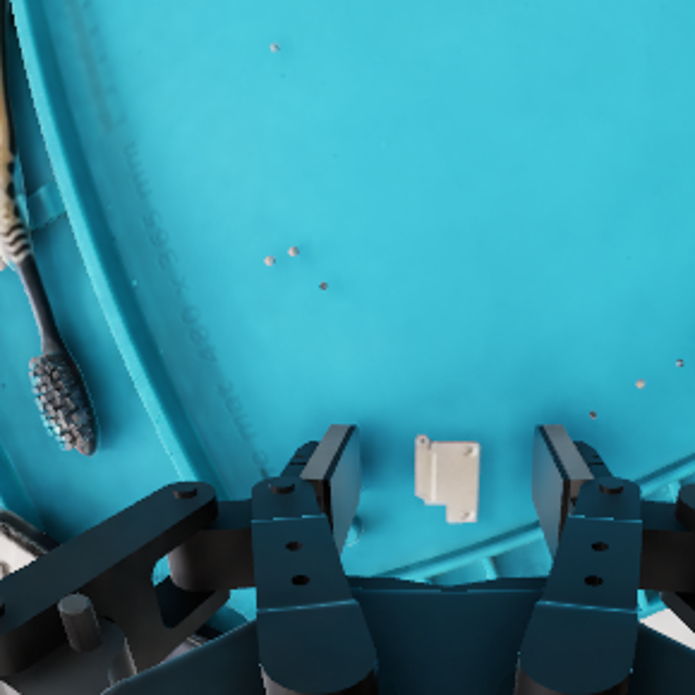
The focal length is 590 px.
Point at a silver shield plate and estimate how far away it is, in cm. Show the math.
Position in the image: (451, 473)
Opposite edges: (414, 477), (478, 479)
Apparent span = √((478 − 414)² + (479 − 477)²) = 64 px
Real span ≈ 1.7 cm
Depth = focal length × real span / apparent span = 590 × 1.7 / 64 = 15.7 cm
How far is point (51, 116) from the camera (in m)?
0.14
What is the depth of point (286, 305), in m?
0.15
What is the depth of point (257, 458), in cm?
15.4
